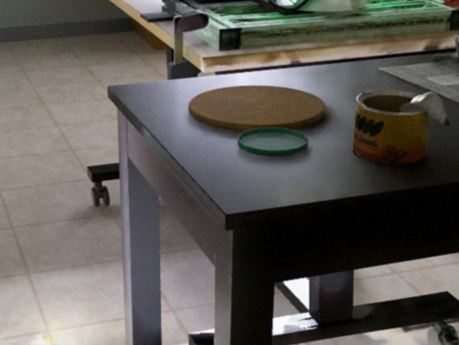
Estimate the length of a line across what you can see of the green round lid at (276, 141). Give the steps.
True size ≈ 8.8 cm
Opposite edges: (237, 141), (308, 141)
Size in the image = 308 − 237 = 71 px
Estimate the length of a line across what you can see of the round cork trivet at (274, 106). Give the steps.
True size ≈ 18.4 cm
Opposite edges: (188, 111), (325, 104)
Size in the image = √((325 − 188)² + (111 − 104)²) = 137 px
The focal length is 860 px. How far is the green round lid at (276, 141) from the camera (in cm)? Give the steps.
Depth = focal length × true size ÷ size in the image = 860 × 8.8 ÷ 71 = 106.6 cm
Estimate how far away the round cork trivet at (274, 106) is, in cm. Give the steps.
Depth = focal length × true size ÷ size in the image = 860 × 18.4 ÷ 137 = 115.5 cm
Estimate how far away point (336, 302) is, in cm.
181.1
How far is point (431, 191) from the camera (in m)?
0.92
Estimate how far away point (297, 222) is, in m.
0.90
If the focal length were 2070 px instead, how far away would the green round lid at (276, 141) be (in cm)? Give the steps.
Depth = focal length × true size ÷ size in the image = 2070 × 8.8 ÷ 71 = 256.6 cm
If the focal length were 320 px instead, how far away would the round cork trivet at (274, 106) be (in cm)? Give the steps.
Depth = focal length × true size ÷ size in the image = 320 × 18.4 ÷ 137 = 43.0 cm
